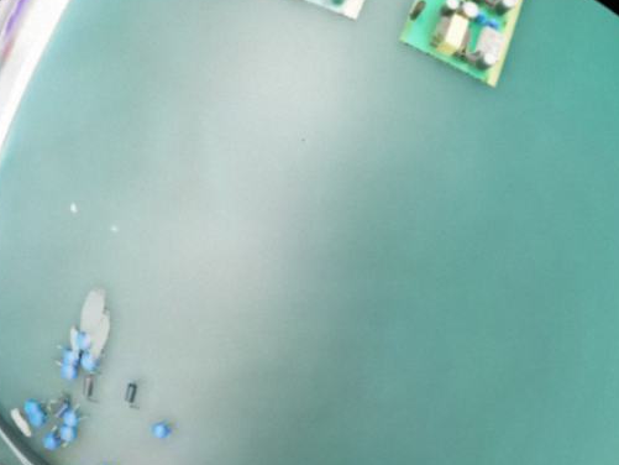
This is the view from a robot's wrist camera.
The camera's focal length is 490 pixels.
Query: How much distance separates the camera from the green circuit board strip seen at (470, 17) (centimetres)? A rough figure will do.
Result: 18 centimetres
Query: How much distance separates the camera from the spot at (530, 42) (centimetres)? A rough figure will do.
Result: 20 centimetres
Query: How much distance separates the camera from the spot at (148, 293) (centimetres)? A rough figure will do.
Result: 19 centimetres
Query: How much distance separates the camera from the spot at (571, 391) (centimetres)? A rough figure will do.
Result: 21 centimetres
